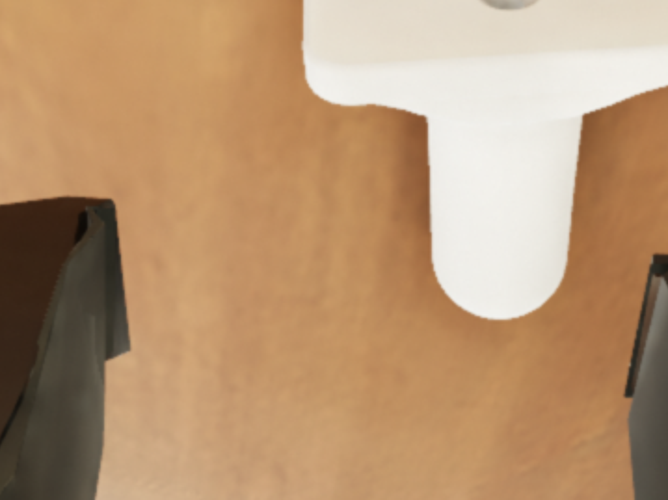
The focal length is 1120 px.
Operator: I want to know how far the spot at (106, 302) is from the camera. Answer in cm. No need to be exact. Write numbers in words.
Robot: eleven centimetres
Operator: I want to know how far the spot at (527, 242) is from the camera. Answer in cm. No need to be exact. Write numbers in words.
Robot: fifteen centimetres
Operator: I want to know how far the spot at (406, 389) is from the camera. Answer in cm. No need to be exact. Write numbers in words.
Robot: twenty centimetres
